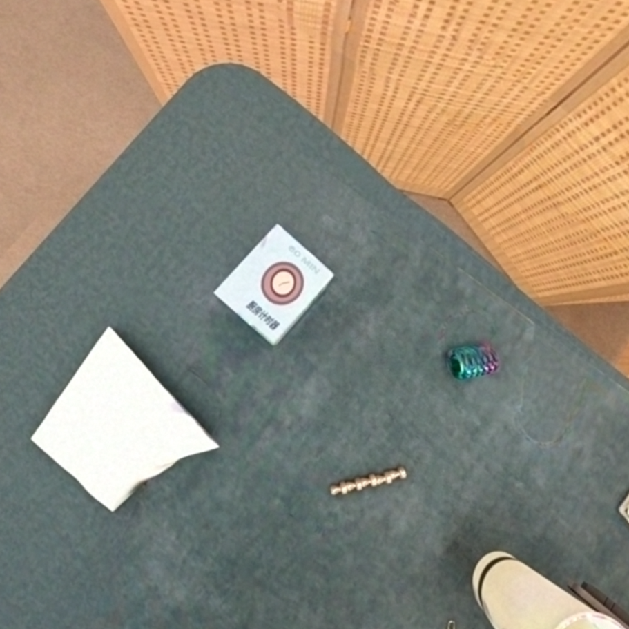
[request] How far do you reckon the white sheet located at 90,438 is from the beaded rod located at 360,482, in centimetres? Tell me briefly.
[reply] That's roughly 27.1cm.
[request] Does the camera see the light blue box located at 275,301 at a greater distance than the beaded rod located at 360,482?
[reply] Nope.
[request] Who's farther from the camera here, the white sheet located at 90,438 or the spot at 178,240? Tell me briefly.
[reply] the spot at 178,240
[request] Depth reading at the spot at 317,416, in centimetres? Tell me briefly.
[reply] 33.5cm.
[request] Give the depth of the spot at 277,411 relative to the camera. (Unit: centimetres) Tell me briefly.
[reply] Approximately 33.3cm.
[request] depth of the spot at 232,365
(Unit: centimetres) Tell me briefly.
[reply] Roughly 33.2cm.
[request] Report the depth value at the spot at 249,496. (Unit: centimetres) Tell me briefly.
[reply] Roughly 32.4cm from the viewpoint.
